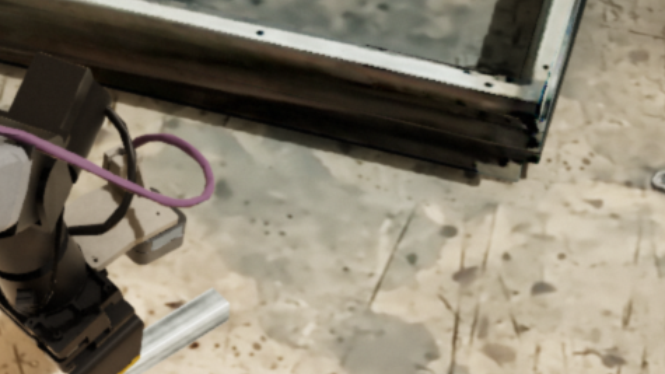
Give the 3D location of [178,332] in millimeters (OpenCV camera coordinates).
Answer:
(-108, 102, 2206)

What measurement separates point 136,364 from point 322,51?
0.275 meters

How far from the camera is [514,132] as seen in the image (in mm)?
2307

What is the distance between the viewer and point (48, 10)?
2.323 meters

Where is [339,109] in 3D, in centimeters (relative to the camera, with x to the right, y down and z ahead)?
(0.5, -5.7, 234.9)

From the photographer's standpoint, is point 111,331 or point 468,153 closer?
point 111,331

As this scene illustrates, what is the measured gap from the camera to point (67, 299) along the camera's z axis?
2040 mm

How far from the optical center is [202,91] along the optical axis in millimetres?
2366

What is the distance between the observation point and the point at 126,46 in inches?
92.50

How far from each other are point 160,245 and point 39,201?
186 mm

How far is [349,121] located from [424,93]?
0.296ft

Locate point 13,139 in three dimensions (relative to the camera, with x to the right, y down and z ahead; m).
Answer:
(-0.190, -0.028, 1.869)

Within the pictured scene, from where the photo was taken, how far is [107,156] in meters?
2.074

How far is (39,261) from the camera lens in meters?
1.990

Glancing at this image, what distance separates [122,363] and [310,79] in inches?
12.97

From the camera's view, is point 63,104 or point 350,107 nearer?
point 63,104

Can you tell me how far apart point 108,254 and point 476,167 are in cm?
39.7

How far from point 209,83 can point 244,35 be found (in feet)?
0.275

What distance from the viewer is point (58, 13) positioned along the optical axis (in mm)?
2335

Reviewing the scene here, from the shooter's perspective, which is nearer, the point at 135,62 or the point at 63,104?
the point at 63,104

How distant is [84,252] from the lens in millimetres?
2055
